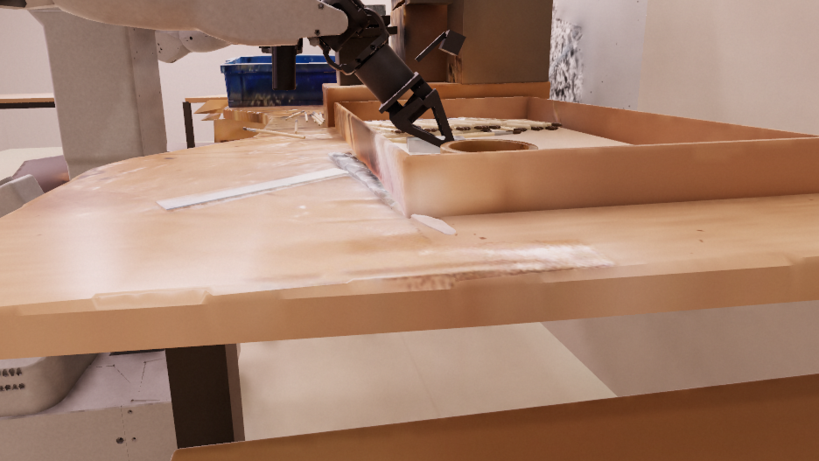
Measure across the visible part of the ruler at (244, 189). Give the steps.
Physical size ≈ 20.1 cm
Edges: (160, 205), (346, 170)
Size in pixels = sqrt((346 - 160)^2 + (205 - 170)^2) = 189 px
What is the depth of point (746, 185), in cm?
41.2
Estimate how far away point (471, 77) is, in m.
0.97
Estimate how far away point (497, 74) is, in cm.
98.0
